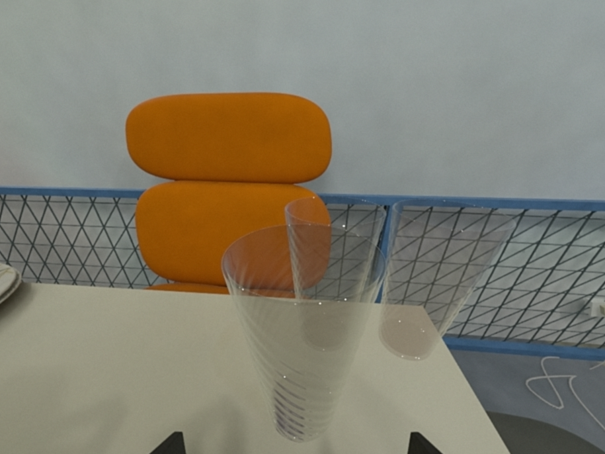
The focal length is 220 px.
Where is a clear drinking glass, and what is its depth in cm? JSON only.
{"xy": [318, 272], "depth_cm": 16.4}
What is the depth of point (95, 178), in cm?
95.5
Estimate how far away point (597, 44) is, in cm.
61.8
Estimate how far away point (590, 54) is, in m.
0.63
